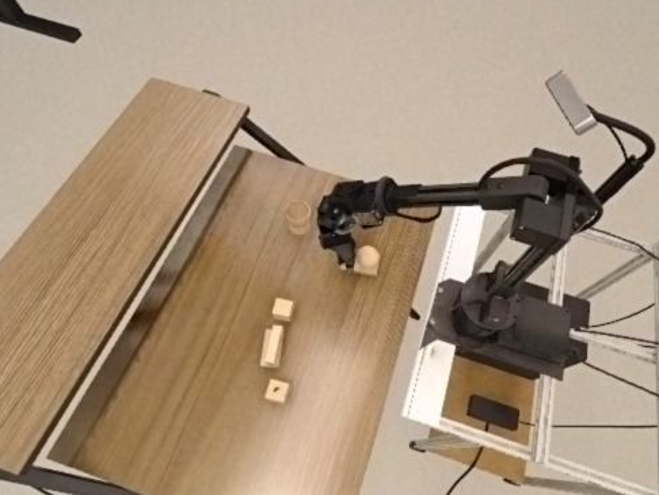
1. Guess how far point <575, 311> is from the lens. (in centimeters)
98.2
2. How far back from the lens is the wooden cup seen at <294, 217>, in centimeters?
79.2
3. How far away from the viewer does point <532, 350> sit, in centimeters?
66.2
4. Can you see whether point <168, 482> or point <128, 144> is farther from the camera?
point <128, 144>
5. Which one is farther, camera-wise: point <391, 187> or point <602, 284>?
point <602, 284>
6. How much distance separates the camera from point <384, 320>, in centimeters?
72.5
